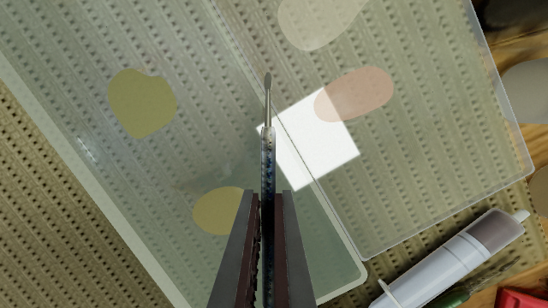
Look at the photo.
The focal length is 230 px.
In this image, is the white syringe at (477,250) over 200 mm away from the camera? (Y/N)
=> N
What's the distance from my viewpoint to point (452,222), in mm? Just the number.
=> 123
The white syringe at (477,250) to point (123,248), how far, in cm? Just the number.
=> 17.7
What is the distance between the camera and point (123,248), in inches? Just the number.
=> 4.9
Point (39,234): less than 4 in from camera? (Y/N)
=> N
